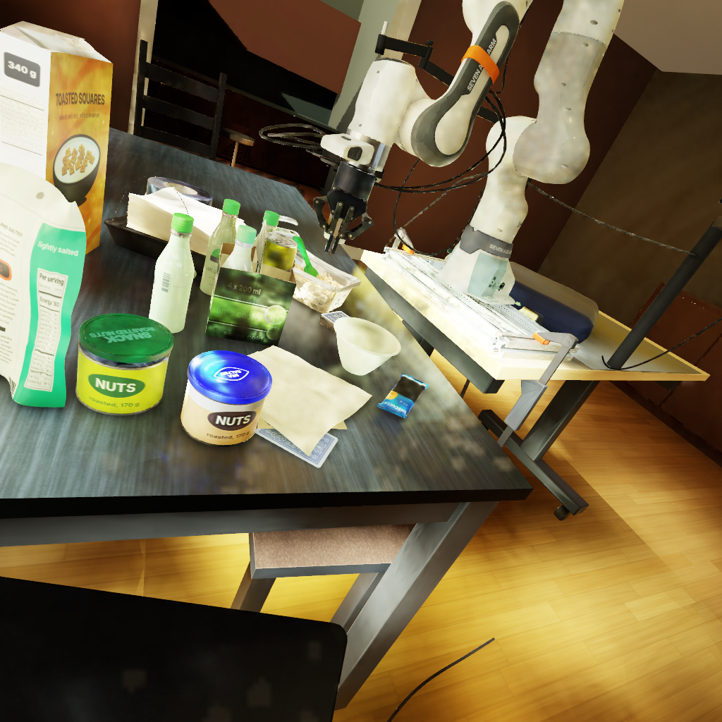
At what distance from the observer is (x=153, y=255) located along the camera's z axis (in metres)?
0.784

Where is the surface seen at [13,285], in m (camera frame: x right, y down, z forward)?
(-0.309, -0.067, 0.377)

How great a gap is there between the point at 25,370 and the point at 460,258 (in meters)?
0.863

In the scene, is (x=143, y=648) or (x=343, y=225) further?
(x=343, y=225)

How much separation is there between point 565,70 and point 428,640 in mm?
1371

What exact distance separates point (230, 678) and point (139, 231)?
0.734m

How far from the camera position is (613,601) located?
4.954 ft

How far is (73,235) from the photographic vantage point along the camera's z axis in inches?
13.84

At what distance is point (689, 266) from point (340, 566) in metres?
1.008

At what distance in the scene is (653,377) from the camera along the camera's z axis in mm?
1280

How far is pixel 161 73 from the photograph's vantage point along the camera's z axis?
200.0 centimetres

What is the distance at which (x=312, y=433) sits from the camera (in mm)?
519

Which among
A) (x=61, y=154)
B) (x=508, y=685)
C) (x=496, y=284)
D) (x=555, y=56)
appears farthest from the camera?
(x=508, y=685)

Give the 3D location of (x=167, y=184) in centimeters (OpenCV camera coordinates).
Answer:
(-49.2, -44.9, 107.4)

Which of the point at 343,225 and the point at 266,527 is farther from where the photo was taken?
the point at 343,225

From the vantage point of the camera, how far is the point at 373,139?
0.758 meters

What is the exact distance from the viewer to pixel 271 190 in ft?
5.610
